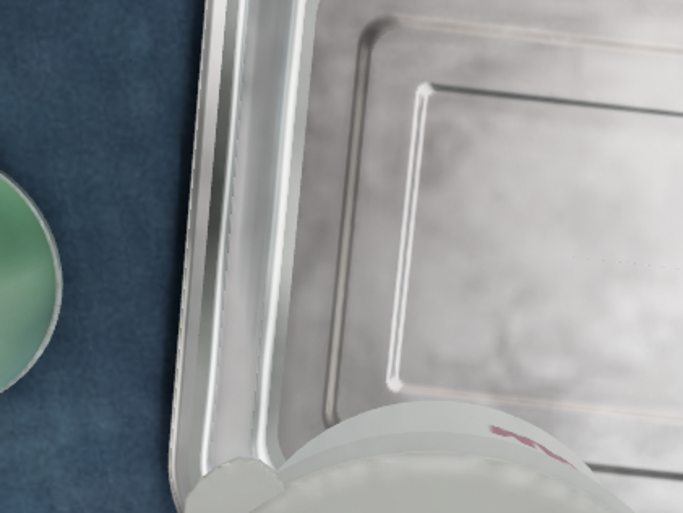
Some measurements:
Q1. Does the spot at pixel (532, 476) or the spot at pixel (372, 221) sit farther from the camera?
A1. spot at pixel (372, 221)

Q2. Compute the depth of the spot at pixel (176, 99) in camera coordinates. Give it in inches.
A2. 17.9

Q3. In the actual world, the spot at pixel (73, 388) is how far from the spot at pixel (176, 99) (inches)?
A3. 3.2

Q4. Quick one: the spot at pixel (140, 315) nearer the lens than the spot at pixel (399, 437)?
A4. No

